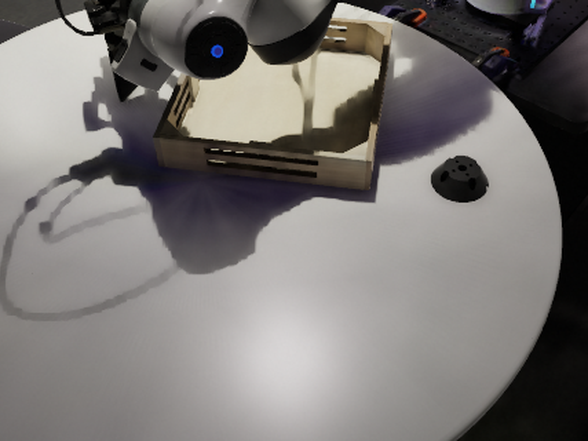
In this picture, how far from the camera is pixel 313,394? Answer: 80 centimetres
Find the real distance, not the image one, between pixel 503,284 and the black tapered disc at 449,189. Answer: 15 centimetres
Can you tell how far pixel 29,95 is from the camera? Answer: 113 centimetres
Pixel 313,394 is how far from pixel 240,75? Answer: 54 centimetres
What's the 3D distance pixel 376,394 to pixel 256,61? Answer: 58 centimetres
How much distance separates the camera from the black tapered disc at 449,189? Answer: 97 centimetres
